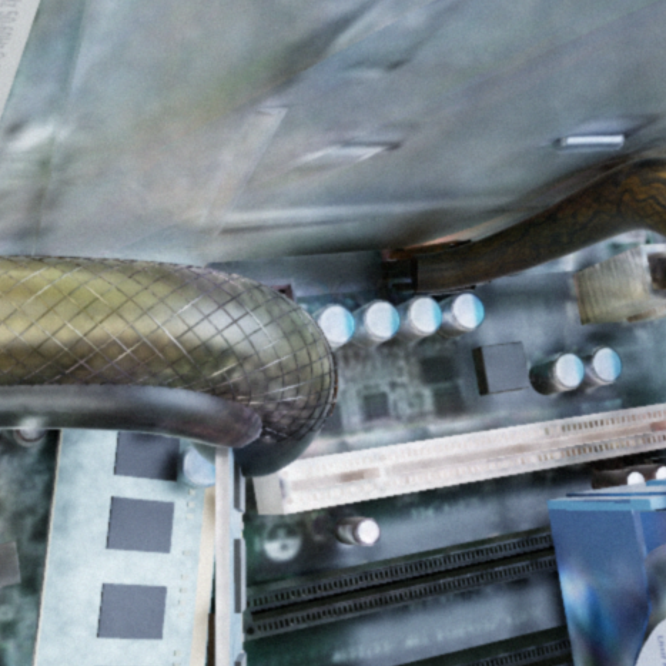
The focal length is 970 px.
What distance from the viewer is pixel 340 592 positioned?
0.17m

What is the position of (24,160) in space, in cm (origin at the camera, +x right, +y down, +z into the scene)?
(-3.8, -2.1, 12.0)

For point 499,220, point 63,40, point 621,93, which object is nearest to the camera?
point 63,40

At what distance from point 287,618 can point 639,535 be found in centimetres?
6.1

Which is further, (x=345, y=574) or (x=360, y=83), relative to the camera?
(x=345, y=574)

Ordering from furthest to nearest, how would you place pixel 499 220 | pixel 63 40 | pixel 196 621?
pixel 499 220 → pixel 196 621 → pixel 63 40

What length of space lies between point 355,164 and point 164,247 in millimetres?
44

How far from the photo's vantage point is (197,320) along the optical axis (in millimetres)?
95

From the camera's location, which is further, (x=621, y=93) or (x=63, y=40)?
(x=621, y=93)

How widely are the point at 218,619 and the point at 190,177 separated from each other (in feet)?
0.20

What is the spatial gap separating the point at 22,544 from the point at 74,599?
1.4 centimetres

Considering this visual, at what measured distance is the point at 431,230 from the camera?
0.19 m

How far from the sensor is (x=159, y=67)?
0.10 m

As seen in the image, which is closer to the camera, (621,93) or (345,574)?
(621,93)

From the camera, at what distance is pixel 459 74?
0.11 metres

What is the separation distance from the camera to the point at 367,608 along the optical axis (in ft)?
0.56

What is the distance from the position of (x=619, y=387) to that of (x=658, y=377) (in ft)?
0.04

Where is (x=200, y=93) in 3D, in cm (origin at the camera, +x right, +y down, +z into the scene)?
(-1.4, -2.6, 10.6)

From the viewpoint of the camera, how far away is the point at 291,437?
111 mm

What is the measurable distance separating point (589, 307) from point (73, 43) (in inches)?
5.56

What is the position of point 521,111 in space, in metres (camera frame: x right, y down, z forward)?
(0.025, -0.029, 0.130)

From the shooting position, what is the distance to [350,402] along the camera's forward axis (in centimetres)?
18.9

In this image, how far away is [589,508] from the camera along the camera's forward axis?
0.567ft
